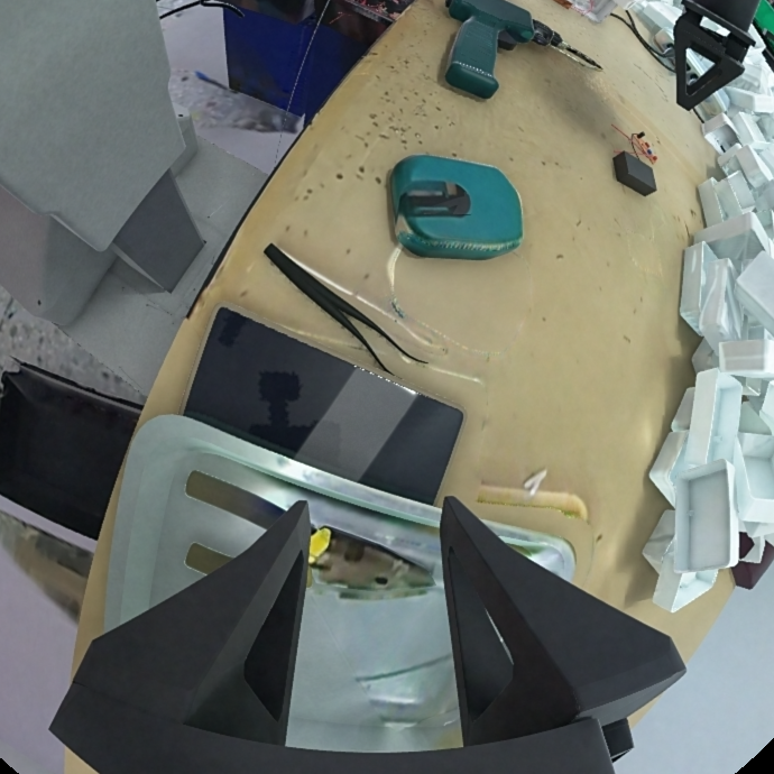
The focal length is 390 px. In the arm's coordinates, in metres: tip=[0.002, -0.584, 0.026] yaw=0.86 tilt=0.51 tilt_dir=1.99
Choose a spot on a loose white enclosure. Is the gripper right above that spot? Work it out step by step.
Loose white enclosure: at (765, 470)
Where the gripper would land: (330, 455)
Gap right in the image ≈ 0.374 m
Gap up in the image ≈ -0.047 m
Image right, in the arm's axes = (cos(yaw), sin(yaw)) = (cos(0.86), sin(0.86)) = (0.652, 0.758)
Image up, in the arm's axes = (-sin(yaw), cos(yaw)) = (-0.758, 0.652)
Move = gap right × image right + gap up × image up = 0.374 × (0.652, 0.758) + (-0.047) × (-0.758, 0.652) = (0.279, 0.253) m
New position = tip + move = (0.002, -0.584) + (0.279, 0.253) = (0.281, -0.331) m
Distance to move = √(0.279² + 0.253²) = 0.377 m
Lined up (within 0.02 m)? 0.377 ≥ 0.02, so no
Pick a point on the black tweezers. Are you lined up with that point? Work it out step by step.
Black tweezers: at (332, 309)
Where the gripper would land: (330, 455)
Gap right in the image ≈ 0.000 m
Gap up in the image ≈ 0.082 m
Image right, in the arm's axes = (cos(yaw), sin(yaw)) = (cos(0.86), sin(0.86)) = (0.652, 0.758)
Image up, in the arm's axes = (-sin(yaw), cos(yaw)) = (-0.758, 0.652)
Move = gap right × image right + gap up × image up = 0.000 × (0.652, 0.758) + 0.082 × (-0.758, 0.652) = (-0.062, 0.053) m
New position = tip + move = (0.002, -0.584) + (-0.062, 0.053) = (-0.060, -0.531) m
Distance to move = √((-0.062)² + 0.053²) = 0.082 m
Lined up (within 0.02 m)? 0.082 ≥ 0.02, so no
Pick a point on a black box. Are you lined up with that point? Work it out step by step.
Black box: at (638, 171)
Where the gripper would land: (330, 455)
Gap right in the image ≈ 0.282 m
Gap up in the image ≈ 0.241 m
Image right, in the arm's axes = (cos(yaw), sin(yaw)) = (cos(0.86), sin(0.86)) = (0.652, 0.758)
Image up, in the arm's axes = (-sin(yaw), cos(yaw)) = (-0.758, 0.652)
Move = gap right × image right + gap up × image up = 0.282 × (0.652, 0.758) + 0.241 × (-0.758, 0.652) = (0.001, 0.371) m
New position = tip + move = (0.002, -0.584) + (0.001, 0.371) = (0.003, -0.213) m
Distance to move = √(0.001² + 0.371²) = 0.371 m
Lined up (within 0.02 m)? 0.371 ≥ 0.02, so no
